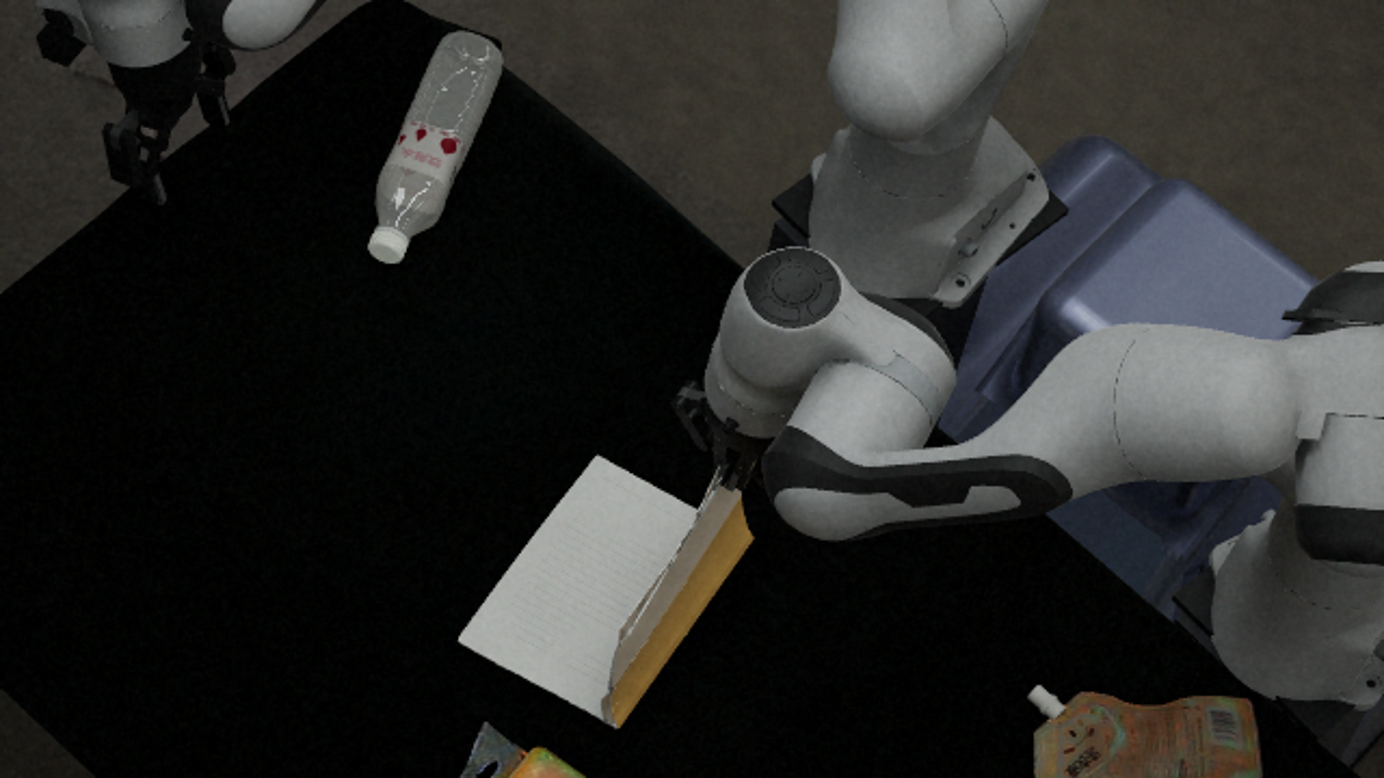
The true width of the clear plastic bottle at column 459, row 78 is 6 centimetres.
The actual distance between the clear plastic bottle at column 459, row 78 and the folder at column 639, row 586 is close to 49 centimetres.
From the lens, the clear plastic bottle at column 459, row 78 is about 370 centimetres away.
